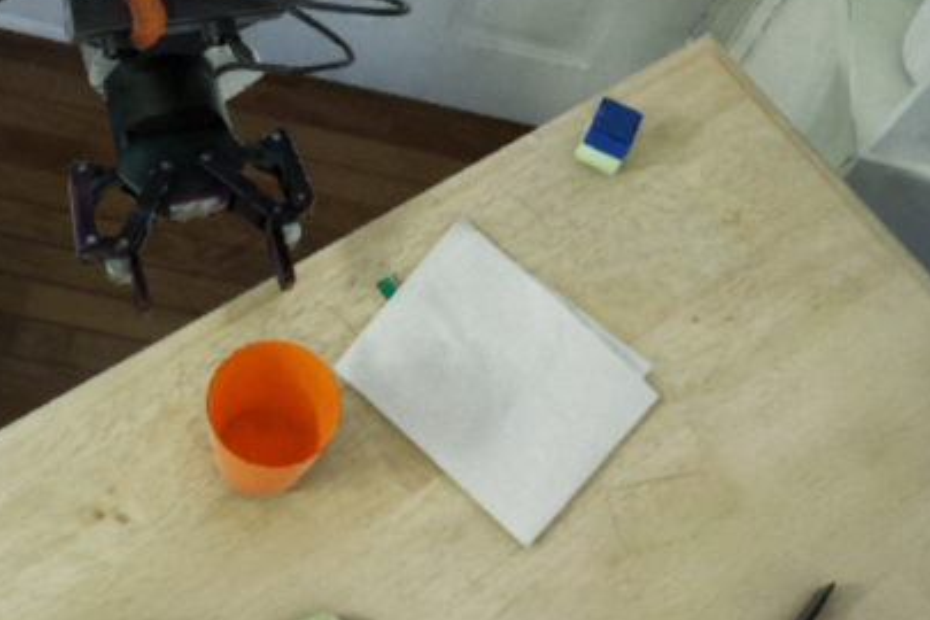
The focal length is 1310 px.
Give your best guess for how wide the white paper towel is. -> 18.6 cm
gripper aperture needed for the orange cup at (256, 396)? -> 7.8 cm
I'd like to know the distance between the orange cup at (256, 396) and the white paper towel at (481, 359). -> 15.4 cm
